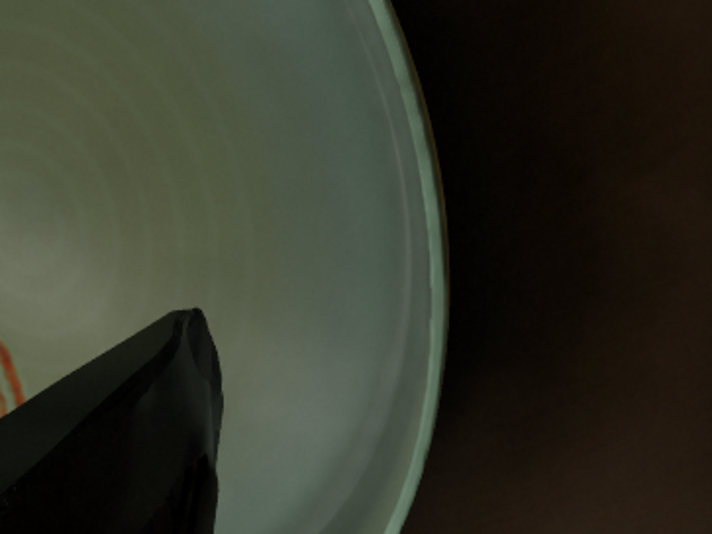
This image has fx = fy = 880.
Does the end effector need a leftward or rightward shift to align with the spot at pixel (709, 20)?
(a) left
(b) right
(b) right
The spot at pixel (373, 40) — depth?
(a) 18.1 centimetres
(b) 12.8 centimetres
(b) 12.8 centimetres
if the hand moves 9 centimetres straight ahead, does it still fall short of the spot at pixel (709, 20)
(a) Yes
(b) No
(b) No
